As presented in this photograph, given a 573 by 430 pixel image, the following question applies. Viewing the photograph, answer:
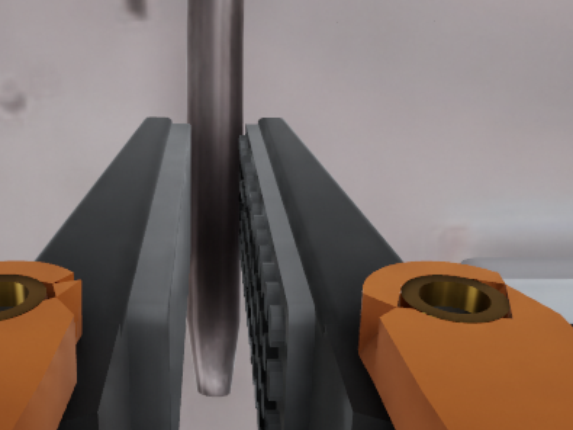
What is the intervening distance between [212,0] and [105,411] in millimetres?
78

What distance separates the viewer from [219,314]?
0.352 feet

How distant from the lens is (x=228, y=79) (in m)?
0.104

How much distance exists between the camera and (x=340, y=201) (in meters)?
0.070

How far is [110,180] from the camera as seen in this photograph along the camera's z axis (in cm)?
7.3

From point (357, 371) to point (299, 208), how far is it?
2.9 centimetres

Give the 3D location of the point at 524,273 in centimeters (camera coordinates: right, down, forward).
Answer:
(5.0, 1.2, 14.7)

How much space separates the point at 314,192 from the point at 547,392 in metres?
0.043

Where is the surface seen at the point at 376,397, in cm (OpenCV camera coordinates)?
(0.5, 1.0, 3.8)

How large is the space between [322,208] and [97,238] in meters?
0.022

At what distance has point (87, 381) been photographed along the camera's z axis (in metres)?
0.038

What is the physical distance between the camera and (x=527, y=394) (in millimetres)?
31

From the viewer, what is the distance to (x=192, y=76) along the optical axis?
0.343 feet

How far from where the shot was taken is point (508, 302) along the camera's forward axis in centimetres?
4.0

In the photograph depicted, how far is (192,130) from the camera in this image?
105mm

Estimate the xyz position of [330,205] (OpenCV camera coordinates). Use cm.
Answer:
(0.4, -0.1, 6.8)
